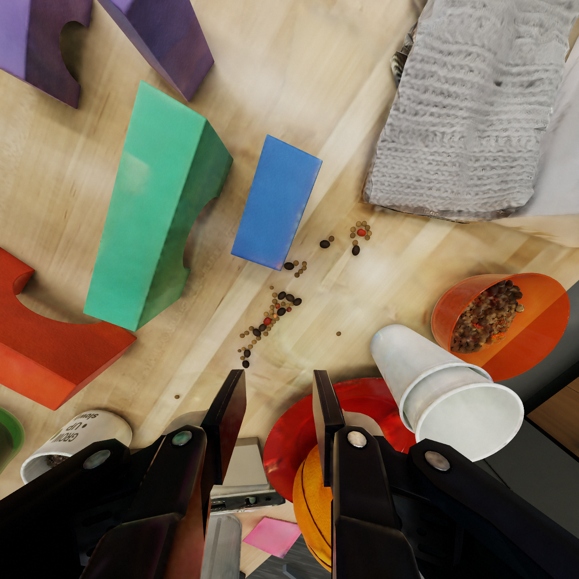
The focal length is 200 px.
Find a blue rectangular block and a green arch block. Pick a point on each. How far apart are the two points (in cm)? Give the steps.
Blue rectangular block: pixel (274, 174), depth ≈ 12.5 cm
Green arch block: pixel (125, 280), depth ≈ 14.0 cm
Difference across the image ≈ 12.2 cm
Depth difference = 14.0 − 12.5 = 1.5 cm
Distance = √(difference across the image² + depth difference²) = √(12.2² + 1.5²) = 12.3 cm
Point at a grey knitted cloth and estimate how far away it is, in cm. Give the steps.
Location: (465, 134)
Edges: (395, 85), (550, 119)
Size in pixels = √((550 − 395)² + (119 − 85)²) = 159 px
Physical size ≈ 12.8 cm
Depth = focal length × physical size / size in pixels = 200 × 12.8 / 159 = 16.1 cm
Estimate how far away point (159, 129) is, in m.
0.115
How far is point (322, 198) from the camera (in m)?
0.201
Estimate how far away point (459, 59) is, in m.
0.144
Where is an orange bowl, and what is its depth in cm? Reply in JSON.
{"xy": [501, 359], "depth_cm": 23.3}
